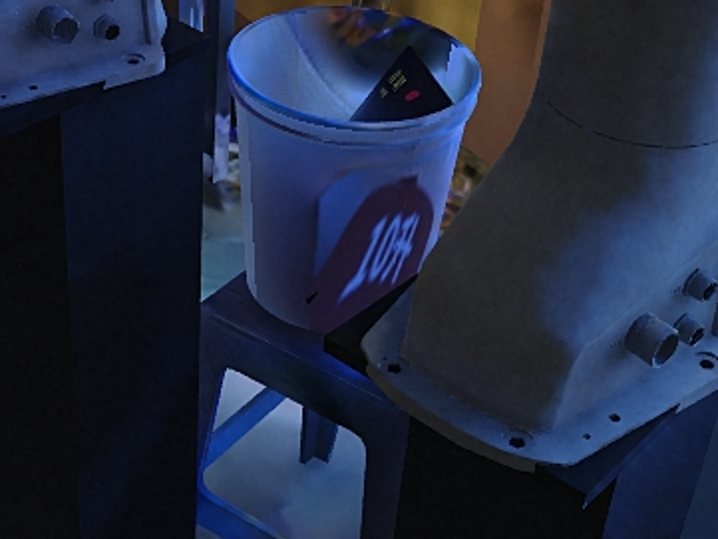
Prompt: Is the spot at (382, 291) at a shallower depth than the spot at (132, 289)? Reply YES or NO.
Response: NO

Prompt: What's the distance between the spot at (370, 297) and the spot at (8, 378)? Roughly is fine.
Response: 0.3 meters

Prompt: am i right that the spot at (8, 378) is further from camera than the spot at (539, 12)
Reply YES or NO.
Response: NO

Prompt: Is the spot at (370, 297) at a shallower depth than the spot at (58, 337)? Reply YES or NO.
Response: NO

